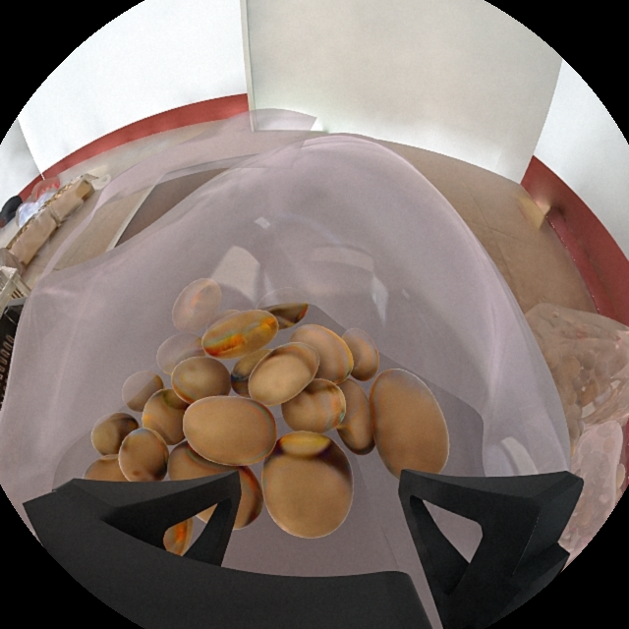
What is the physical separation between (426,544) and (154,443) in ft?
0.546

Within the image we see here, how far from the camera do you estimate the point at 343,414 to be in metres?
0.153

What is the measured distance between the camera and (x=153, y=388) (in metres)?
0.172

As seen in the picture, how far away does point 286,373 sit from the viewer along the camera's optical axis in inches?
5.97

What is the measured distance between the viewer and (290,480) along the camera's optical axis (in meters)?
0.121

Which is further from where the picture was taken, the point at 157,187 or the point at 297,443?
the point at 157,187

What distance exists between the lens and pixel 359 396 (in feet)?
0.573

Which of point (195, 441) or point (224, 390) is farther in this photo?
point (224, 390)

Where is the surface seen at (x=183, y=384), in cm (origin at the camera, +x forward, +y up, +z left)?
(15.6, -5.1, 9.5)

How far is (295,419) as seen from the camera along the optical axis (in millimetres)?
157

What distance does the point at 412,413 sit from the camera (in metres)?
0.145

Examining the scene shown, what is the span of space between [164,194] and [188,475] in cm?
52.3

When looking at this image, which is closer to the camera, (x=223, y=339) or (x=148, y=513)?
(x=148, y=513)

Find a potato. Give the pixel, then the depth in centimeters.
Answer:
[322,399], 15.0 centimeters

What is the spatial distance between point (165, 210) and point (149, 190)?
160 millimetres

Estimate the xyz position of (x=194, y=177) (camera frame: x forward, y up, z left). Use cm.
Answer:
(44.8, 30.8, 27.1)

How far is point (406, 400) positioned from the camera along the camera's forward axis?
5.96 inches

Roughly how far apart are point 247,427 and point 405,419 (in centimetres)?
10.0
